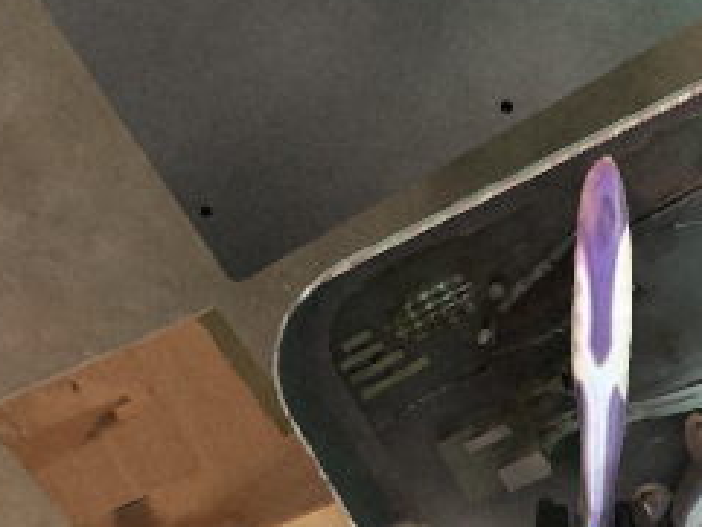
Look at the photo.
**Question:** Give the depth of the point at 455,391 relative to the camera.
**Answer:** 19.2 cm.

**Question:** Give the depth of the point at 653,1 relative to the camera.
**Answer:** 41.5 cm.

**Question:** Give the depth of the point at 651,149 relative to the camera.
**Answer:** 15.8 cm.

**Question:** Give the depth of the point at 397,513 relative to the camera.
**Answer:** 20.6 cm.

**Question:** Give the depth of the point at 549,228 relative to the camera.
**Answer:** 17.1 cm.

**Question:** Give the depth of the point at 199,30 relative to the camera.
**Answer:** 50.8 cm.

